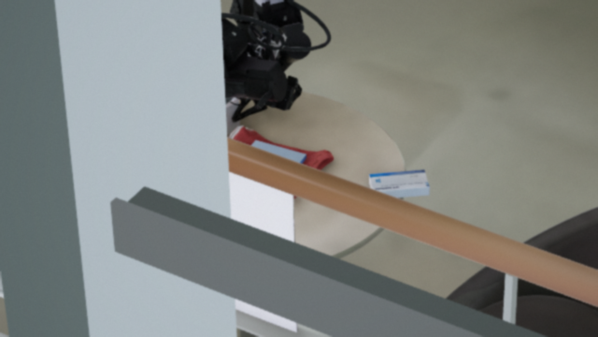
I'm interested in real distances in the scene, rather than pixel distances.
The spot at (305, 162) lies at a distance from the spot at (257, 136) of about 0.13 m.
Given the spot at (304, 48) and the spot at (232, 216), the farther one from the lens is the spot at (304, 48).
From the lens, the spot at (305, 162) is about 4.13 m away.
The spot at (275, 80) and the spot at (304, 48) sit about 0.31 m from each other.
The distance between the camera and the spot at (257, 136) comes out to 4.21 m.
